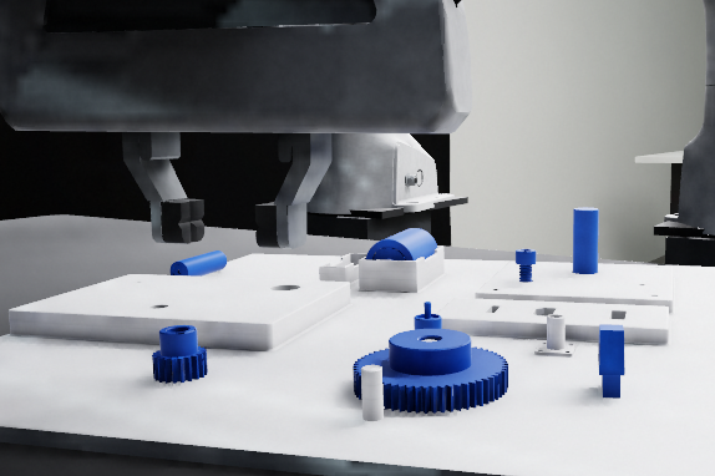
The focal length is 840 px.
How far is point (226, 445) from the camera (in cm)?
28.2
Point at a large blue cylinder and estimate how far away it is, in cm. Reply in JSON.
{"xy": [424, 247], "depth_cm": 55.4}
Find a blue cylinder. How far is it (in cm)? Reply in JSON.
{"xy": [206, 262], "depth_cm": 59.2}
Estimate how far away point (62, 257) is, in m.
0.734
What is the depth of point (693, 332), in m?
0.419
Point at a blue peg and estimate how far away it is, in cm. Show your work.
Position in the image: (581, 217)
Edges: (586, 208), (586, 274)
Apparent size = 274 - 208 = 66 px
Actual size: about 4.2 cm
Distance = focal length * actual size / apparent size = 840 * 4.2 / 66 = 53.5 cm
